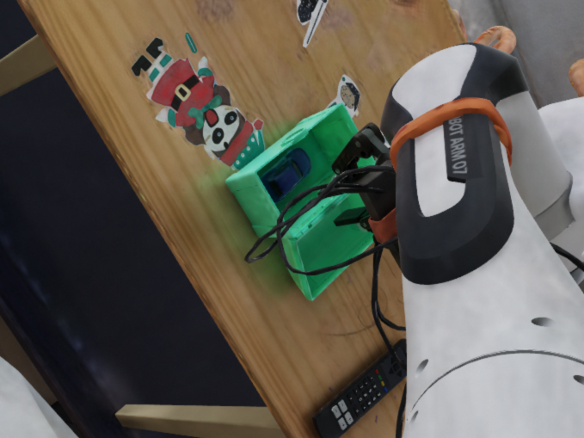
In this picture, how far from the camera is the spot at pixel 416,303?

The depth is 432 millimeters.

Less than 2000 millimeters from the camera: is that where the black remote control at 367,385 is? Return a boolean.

true

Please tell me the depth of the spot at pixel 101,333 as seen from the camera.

It's 1355 millimeters away.

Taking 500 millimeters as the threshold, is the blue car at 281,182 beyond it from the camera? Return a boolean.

true

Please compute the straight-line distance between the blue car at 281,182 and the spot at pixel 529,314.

That's roughly 535 millimeters.

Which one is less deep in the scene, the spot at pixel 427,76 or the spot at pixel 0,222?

I'd say the spot at pixel 427,76.

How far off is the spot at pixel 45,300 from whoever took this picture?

Looks like 1308 millimeters.

